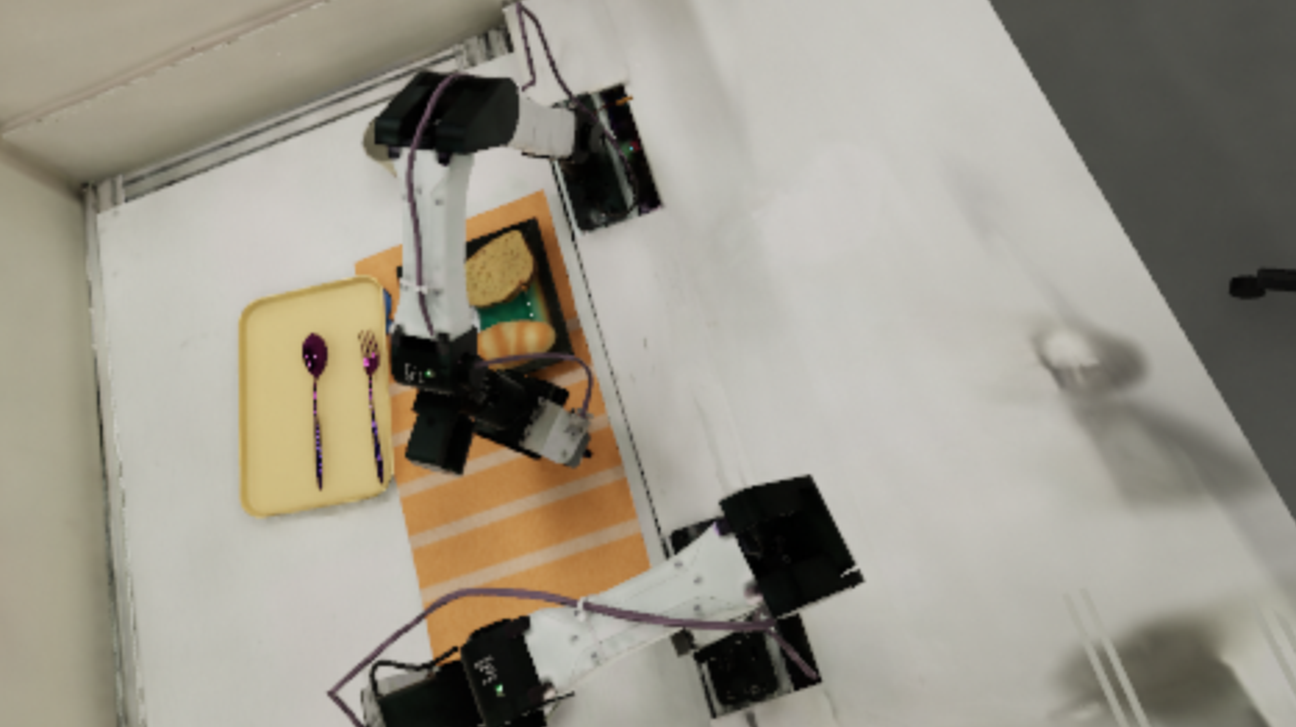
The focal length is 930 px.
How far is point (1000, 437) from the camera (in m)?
1.04
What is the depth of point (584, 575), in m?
1.11
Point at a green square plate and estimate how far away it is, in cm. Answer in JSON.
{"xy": [548, 312], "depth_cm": 119.5}
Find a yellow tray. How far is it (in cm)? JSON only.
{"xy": [342, 442], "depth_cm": 122.5}
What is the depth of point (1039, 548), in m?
1.00
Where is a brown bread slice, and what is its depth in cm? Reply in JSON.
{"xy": [498, 278], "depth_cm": 120.6}
